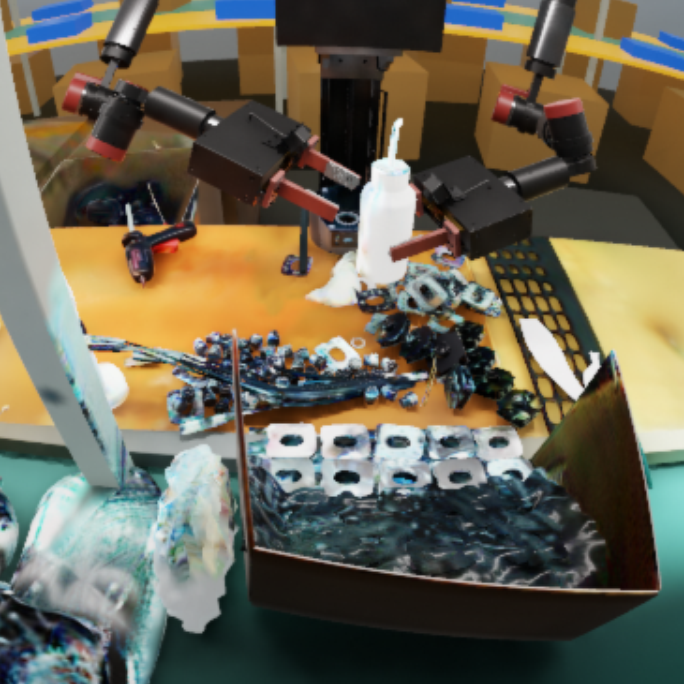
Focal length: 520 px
Say which is nearer to the lens: the spot at pixel (147, 435) or the whitish bag at pixel (205, 538).
whitish bag at pixel (205, 538)
Tell me how far into the scene the white squeeze bottle at pixel (377, 220) sits, measured from the camera. Answer in centimetres.
55
What is the depth value of the white strip at pixel (559, 373)? Answer in centimetres.
62
Which lies at a shorter distance from the camera: the spot at pixel (111, 385) or the spot at pixel (349, 559)?
spot at pixel (349, 559)
For my depth test, please say which of the spot at pixel (265, 445) and the spot at pixel (321, 506) is the farther object.
spot at pixel (265, 445)
The white strip at pixel (559, 373) to the whitish bag at pixel (205, 538), how far? Answer in centimetres.
47
In this picture, how far from the camera is the spot at pixel (291, 501)? Answer in centimetres.
46
Give me the depth of the spot at pixel (505, 486). Answer in centimetres.
48
